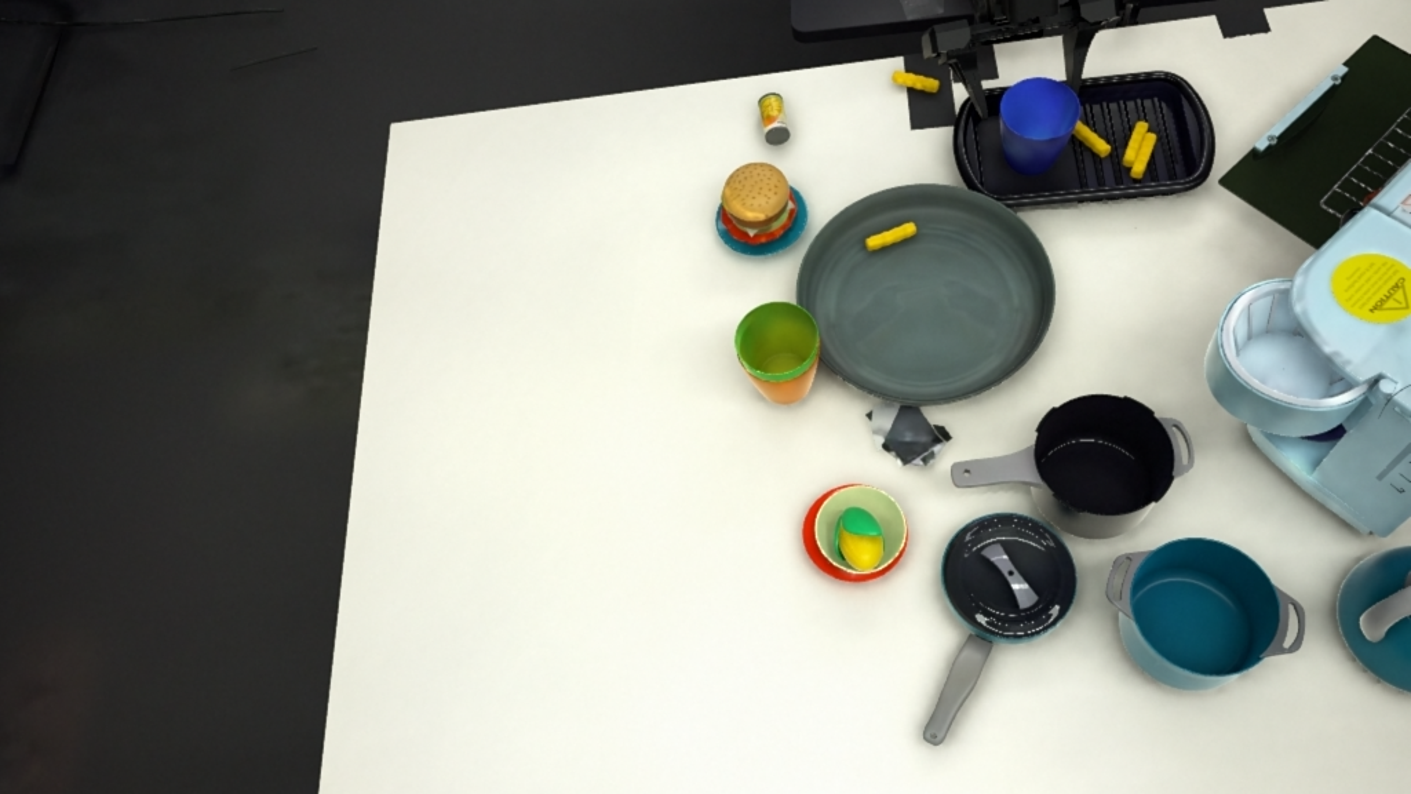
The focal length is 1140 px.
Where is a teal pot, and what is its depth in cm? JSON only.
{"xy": [1171, 597], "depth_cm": 99.3}
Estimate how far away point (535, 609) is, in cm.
108.0
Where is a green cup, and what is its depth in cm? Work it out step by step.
Position in the image: (758, 337)
Edge pixels: (734, 341), (818, 341)
Apparent size = 818 − 734 = 84 px
True size ≈ 7.9 cm
Depth = focal length × true size / apparent size = 1140 × 7.9 / 84 = 107.2 cm
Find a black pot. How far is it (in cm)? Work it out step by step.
Position in the image: (1104, 456)
Edge pixels: (1046, 414), (1115, 537)
Apparent size = √((1115 − 1046)² + (537 − 414)²) = 141 px
True size ≈ 12.5 cm
Depth = focal length × true size / apparent size = 1140 × 12.5 / 141 = 101.1 cm
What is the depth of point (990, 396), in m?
1.103
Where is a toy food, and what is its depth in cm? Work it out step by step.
Position in the image: (859, 552)
Edge pixels: (835, 526), (884, 550)
Apparent size = √((884 − 835)² + (550 − 526)²) = 55 px
True size ≈ 5.0 cm
Depth = focal length × true size / apparent size = 1140 × 5.0 / 55 = 103.6 cm
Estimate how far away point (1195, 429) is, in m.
1.058
